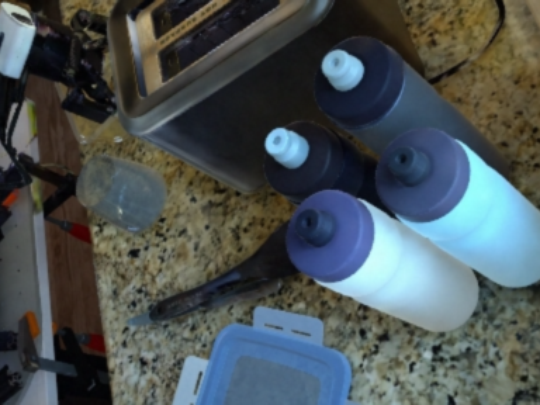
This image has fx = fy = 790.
> Along the viewing direction, how far away is the point at 416,190?
[A] 97.3 cm [B] 15.4 cm [C] 28.5 cm [D] 52.7 cm
[D] 52.7 cm
> From the camera's viewpoint, is the point at 467,260 closer in than the white water bottle at 436,194?
[A] No [B] Yes
[A] No
> In this picture, how far from the camera is the clear drinking glass at 132,207?
[A] 204.5 cm [B] 93.6 cm
[B] 93.6 cm
> How far is the white water bottle at 436,194 from the clear drinking glass at 132,207?
[A] 49.7 cm [B] 95.9 cm [C] 25.8 cm [D] 13.4 cm
[A] 49.7 cm
> How far into the scene is the point at 276,3, counting from the camera?
[A] 76.7 cm [B] 155.5 cm
[A] 76.7 cm
> I'd like the distance from the camera to the point at 266,215.
[A] 50.5 cm [B] 28.9 cm [C] 16.6 cm [D] 88.3 cm
[D] 88.3 cm
